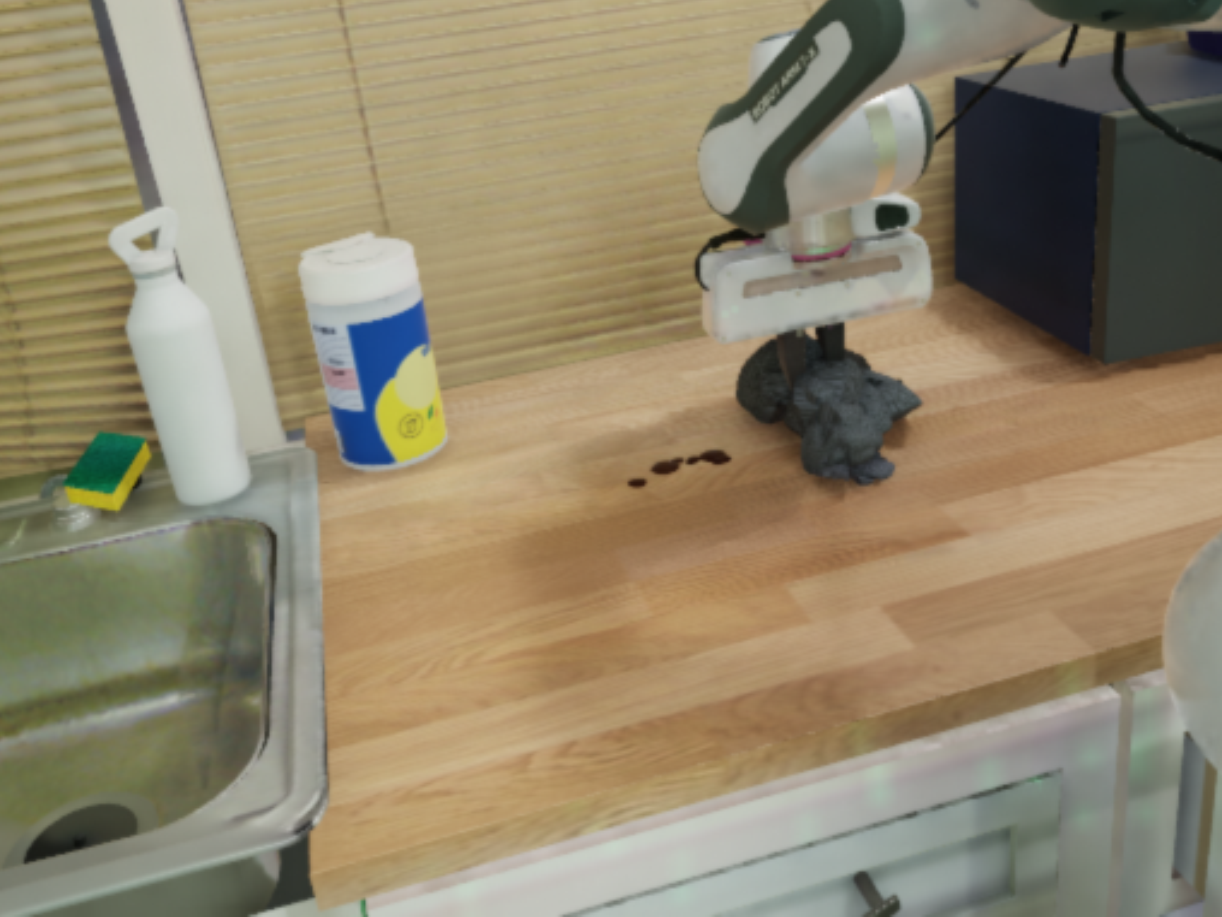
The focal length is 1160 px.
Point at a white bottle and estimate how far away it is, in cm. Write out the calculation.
Position in the image: (188, 335)
Edges: (155, 272), (215, 503)
Span in the image = sqrt((215 - 155)^2 + (503 - 272)^2) = 239 px
True span ≈ 21.9 cm
Distance = focal length * true span / span in the image = 1160 * 21.9 / 239 = 106.3 cm
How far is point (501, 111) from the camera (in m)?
1.203
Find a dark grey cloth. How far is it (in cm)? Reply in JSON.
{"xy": [855, 419], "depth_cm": 96.3}
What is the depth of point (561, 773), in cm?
68.7
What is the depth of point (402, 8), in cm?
114.7
